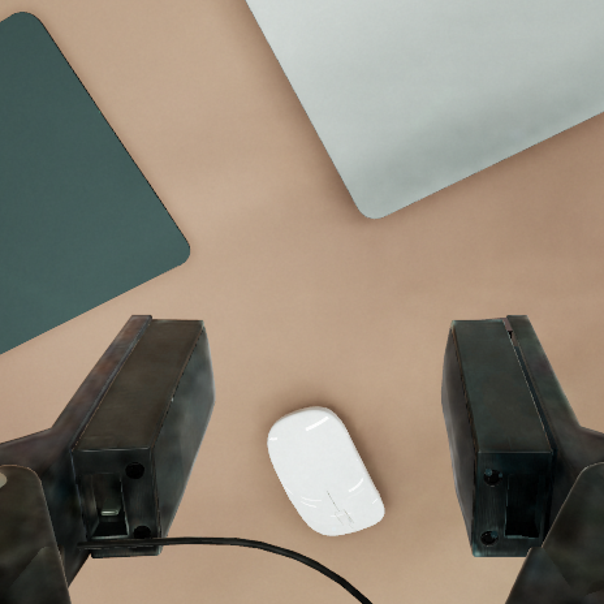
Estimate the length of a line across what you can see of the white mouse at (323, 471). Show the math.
Physical span ≈ 6.0 cm
Opposite edges: (285, 491), (359, 454)
Apparent span = √((359 - 285)² + (491 - 454)²) = 83 px
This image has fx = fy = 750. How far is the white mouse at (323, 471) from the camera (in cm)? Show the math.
Depth = focal length × physical span / apparent span = 750 × 6.0 / 83 = 54.2 cm
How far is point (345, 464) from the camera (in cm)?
50.8
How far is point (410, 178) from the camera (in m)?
0.431
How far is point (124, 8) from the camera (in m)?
0.404
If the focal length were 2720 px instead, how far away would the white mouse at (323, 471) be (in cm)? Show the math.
Depth = focal length × physical span / apparent span = 2720 × 6.0 / 83 = 196.6 cm
